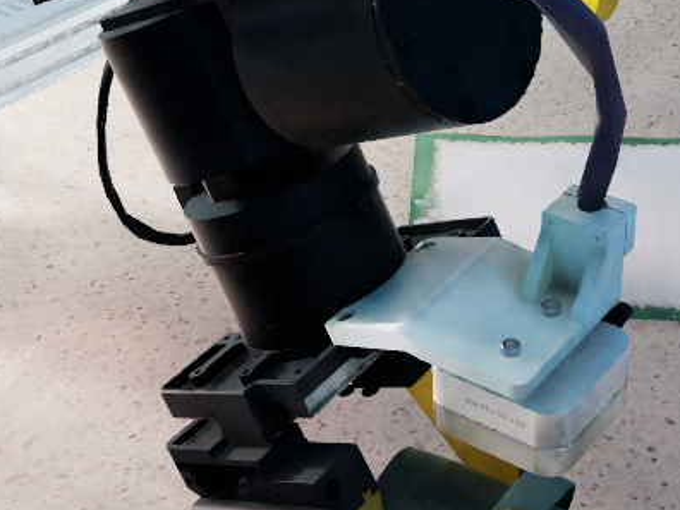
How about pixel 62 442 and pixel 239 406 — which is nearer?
pixel 239 406

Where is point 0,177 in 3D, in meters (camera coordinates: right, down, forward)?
(-0.189, -0.043, 0.824)

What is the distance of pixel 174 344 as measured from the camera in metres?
0.693

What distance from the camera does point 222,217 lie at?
428 mm

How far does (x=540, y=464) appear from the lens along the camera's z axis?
0.394 meters

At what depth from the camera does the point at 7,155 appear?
844 mm

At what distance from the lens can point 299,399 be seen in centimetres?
41.8

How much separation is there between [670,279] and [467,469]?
259 mm

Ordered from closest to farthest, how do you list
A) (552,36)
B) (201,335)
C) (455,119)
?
1. (455,119)
2. (201,335)
3. (552,36)

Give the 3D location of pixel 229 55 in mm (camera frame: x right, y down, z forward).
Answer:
(-30, -55, 410)

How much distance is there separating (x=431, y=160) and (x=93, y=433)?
0.895 ft

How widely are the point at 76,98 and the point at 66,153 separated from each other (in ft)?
0.219

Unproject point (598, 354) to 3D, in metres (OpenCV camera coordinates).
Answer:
(0.068, 0.026, 0.402)

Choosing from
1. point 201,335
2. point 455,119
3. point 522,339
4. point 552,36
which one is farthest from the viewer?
point 552,36

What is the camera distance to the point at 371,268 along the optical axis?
0.437 m

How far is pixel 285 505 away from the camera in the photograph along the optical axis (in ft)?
1.421

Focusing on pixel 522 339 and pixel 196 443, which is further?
pixel 196 443

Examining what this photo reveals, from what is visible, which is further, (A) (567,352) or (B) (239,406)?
(B) (239,406)

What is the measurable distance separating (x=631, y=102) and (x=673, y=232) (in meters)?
0.140

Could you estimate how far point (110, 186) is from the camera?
1.601 feet

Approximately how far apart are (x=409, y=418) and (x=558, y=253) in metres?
0.249

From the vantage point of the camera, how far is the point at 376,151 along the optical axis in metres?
0.836

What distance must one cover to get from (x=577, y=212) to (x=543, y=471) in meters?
0.069
